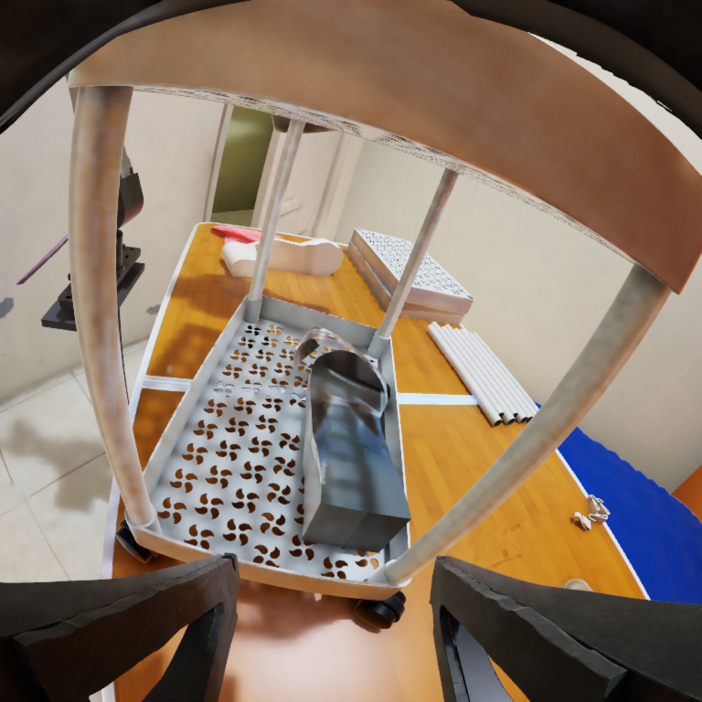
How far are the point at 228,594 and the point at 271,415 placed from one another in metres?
0.26

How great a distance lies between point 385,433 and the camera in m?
0.35

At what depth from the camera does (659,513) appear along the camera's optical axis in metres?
1.02

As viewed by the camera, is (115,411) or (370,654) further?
(370,654)

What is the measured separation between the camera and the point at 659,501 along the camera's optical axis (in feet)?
3.57

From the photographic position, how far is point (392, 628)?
22.6 centimetres

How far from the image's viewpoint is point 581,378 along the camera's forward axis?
0.10 m

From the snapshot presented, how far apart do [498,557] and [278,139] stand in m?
1.36

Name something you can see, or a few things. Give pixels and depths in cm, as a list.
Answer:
- tube [618, 339]: 8.9 cm
- sandal [346, 491]: 21.6 cm

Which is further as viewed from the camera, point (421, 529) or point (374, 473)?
point (421, 529)

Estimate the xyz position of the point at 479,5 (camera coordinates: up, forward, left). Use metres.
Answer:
(0.015, 0.009, -0.006)

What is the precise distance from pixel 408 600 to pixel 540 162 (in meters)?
0.32

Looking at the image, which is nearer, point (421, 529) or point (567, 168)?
point (567, 168)

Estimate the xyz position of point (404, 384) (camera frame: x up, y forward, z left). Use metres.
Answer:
(-0.049, 0.510, -0.078)

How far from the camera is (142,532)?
0.17 m

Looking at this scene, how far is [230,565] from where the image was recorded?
71mm

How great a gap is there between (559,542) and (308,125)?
1.958ft

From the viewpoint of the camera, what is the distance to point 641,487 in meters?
1.14
